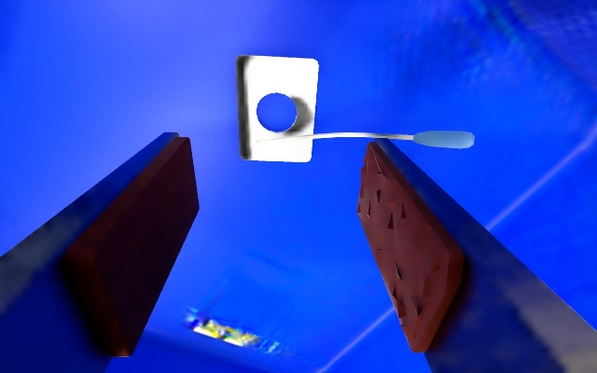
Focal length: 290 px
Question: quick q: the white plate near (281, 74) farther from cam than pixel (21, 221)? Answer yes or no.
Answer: no

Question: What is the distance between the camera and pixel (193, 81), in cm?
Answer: 10.6 centimeters

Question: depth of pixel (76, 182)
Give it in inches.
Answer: 4.9 inches

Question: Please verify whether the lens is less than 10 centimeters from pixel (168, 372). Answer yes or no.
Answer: no

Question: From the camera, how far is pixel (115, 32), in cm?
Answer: 9.8 centimeters

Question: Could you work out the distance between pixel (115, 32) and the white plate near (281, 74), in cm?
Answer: 5.6 centimeters

